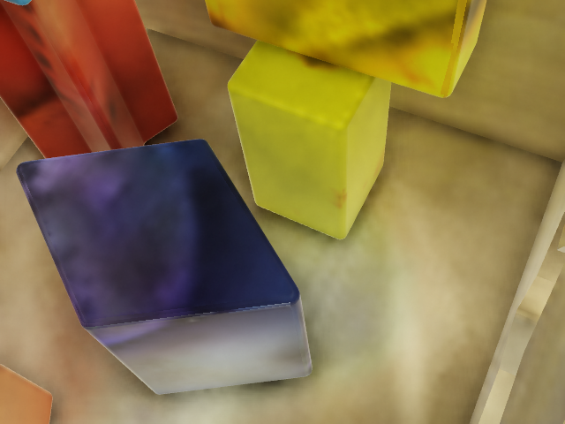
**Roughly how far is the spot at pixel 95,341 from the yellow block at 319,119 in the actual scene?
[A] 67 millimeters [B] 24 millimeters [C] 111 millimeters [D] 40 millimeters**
A

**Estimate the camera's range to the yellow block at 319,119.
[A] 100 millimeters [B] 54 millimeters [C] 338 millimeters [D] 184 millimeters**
A

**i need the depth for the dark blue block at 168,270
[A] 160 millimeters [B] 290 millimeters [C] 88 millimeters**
C

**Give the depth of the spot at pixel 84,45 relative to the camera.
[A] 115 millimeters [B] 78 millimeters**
A

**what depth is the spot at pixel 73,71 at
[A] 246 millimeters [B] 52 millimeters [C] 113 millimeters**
C

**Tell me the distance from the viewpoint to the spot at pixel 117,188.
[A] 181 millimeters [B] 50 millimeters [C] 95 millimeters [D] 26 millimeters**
C

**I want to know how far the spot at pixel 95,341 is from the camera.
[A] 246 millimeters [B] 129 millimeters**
B

